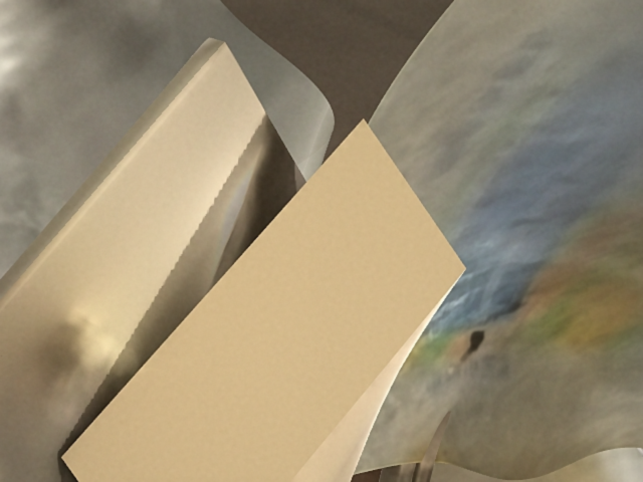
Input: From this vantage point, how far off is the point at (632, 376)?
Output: 124.6 centimeters
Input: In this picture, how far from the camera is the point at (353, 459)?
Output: 67.8 centimeters
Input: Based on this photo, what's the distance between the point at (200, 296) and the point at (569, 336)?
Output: 56.9 centimeters
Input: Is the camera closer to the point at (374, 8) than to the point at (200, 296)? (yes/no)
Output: No
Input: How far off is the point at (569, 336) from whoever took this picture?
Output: 118.5 centimeters
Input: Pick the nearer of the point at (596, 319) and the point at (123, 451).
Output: The point at (123, 451)
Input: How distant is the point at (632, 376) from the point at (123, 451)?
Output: 72.0 centimeters
